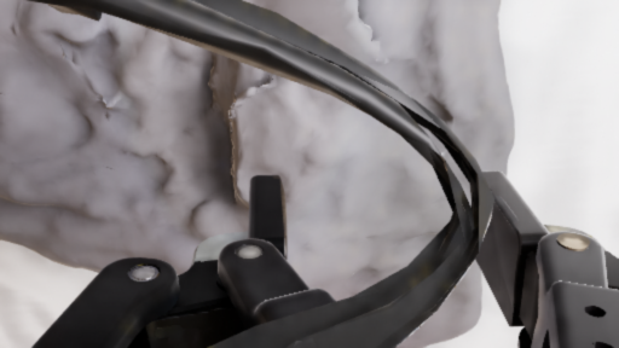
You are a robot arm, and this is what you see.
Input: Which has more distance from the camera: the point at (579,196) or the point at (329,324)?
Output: The point at (579,196)
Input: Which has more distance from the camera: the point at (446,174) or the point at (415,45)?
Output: The point at (415,45)
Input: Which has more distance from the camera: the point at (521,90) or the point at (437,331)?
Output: The point at (437,331)
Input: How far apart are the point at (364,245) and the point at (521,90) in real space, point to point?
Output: 9.1 cm
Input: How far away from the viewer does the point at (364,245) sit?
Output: 29.0 cm
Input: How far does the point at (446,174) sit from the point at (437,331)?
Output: 22.9 cm
